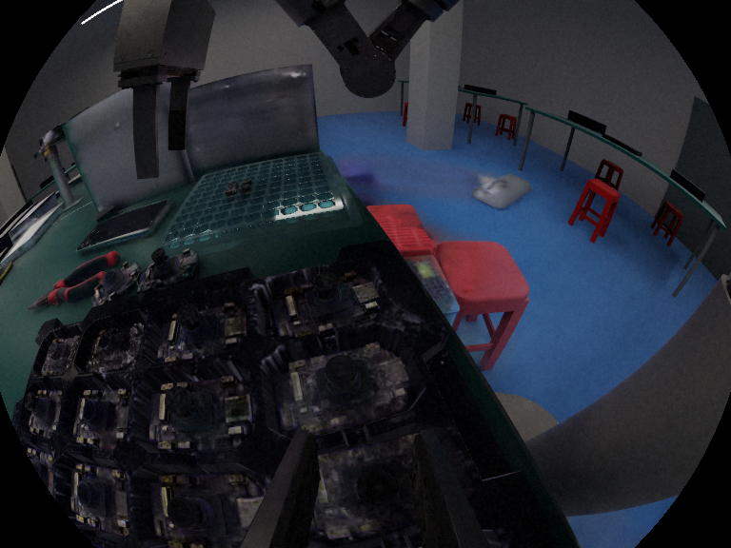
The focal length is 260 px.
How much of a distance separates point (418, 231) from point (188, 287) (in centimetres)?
96.4

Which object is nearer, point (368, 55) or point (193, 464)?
point (193, 464)

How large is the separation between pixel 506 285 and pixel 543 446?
508 mm

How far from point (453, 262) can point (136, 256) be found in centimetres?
75.4

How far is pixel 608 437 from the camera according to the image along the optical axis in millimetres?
139

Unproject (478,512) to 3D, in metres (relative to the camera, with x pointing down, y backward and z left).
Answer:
(0.093, -0.067, -0.044)

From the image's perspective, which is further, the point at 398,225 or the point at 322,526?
the point at 398,225

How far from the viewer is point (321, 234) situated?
234 millimetres

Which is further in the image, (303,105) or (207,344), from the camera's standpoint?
(303,105)

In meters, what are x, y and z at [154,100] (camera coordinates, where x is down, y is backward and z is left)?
(-0.143, -0.134, 0.174)

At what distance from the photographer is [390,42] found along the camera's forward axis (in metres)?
0.26

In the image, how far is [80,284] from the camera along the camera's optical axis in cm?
16.2

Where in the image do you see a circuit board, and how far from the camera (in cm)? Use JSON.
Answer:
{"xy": [304, 404], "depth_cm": 11.3}

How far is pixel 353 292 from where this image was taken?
0.544 feet

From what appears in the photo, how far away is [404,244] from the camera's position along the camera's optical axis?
3.222ft

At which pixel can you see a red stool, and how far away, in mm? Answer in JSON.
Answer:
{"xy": [493, 275], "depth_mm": 720}

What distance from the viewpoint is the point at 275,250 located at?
21.8 centimetres

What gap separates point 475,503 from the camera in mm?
70

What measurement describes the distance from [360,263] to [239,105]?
1.098 feet
